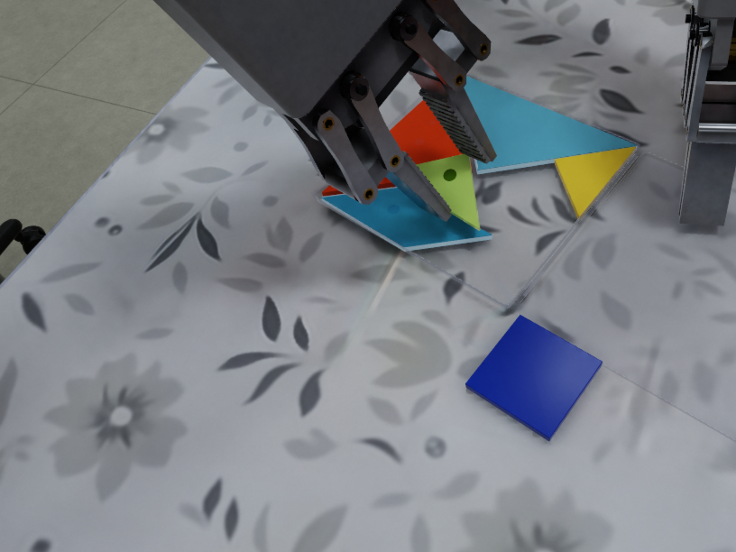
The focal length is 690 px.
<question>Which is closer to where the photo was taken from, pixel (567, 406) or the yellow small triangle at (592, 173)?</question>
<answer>Pixel (567, 406) is the nearer one.</answer>
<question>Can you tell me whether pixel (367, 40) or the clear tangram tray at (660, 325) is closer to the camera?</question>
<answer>That's pixel (367, 40).</answer>
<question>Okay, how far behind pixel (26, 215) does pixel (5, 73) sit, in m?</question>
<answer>Close to 0.336 m.</answer>
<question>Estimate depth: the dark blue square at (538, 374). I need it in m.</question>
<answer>0.336 m or so.</answer>
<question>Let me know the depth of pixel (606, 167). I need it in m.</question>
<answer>Maybe 0.403 m.</answer>
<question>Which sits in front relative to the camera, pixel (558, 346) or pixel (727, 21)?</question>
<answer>Going with pixel (727, 21).</answer>
